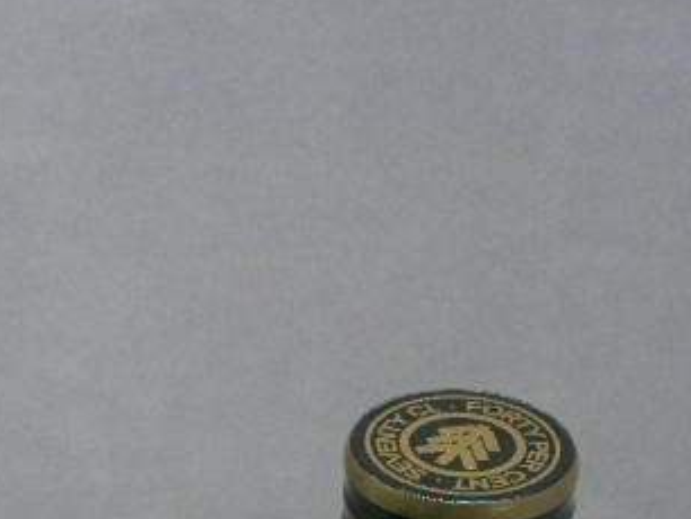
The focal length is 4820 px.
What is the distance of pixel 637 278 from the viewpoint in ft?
3.090

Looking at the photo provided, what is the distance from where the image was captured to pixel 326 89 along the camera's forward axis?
923 mm

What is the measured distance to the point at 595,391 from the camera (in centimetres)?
95.5

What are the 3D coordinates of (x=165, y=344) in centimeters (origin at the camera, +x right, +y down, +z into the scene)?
(-3.5, 1.7, 95.3)

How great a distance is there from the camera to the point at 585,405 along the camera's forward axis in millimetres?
957

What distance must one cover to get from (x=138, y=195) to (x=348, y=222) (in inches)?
1.62

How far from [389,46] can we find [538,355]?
75 millimetres

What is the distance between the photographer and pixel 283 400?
0.959 m

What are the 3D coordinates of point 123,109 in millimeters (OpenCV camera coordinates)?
(-43, -29, 926)

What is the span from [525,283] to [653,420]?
0.041 m

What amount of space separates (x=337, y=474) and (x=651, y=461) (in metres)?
0.063

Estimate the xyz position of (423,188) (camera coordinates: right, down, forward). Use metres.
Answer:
(0.015, -0.014, 0.933)

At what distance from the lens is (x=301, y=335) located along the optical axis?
95.1 cm

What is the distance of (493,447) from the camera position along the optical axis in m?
0.585

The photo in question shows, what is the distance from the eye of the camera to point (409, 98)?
3.028ft

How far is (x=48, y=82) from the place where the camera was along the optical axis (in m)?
0.924
